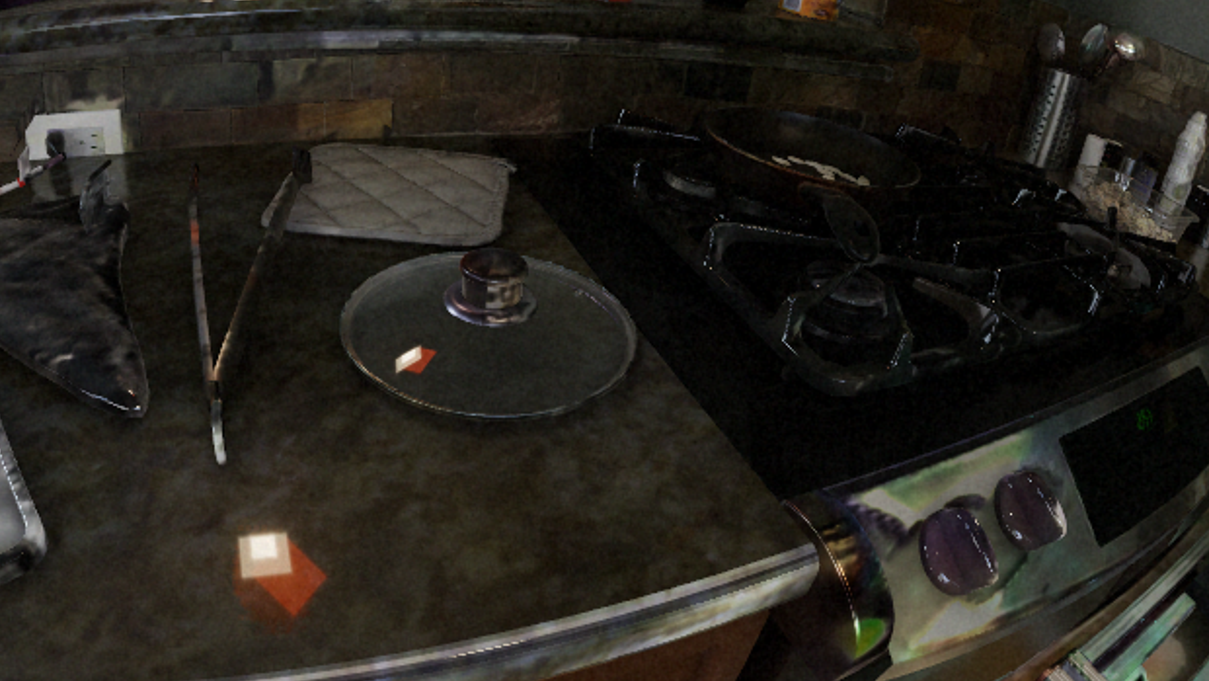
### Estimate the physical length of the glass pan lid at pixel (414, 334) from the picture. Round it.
19 cm.

